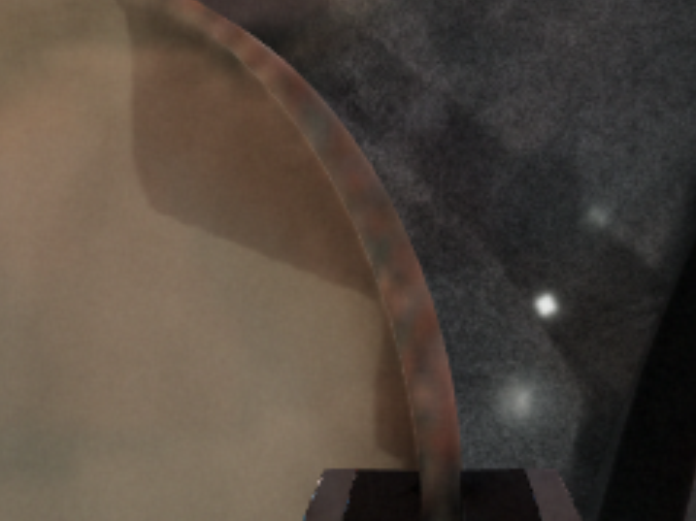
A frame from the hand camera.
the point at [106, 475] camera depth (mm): 140
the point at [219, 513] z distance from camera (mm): 123
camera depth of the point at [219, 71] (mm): 109
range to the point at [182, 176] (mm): 119
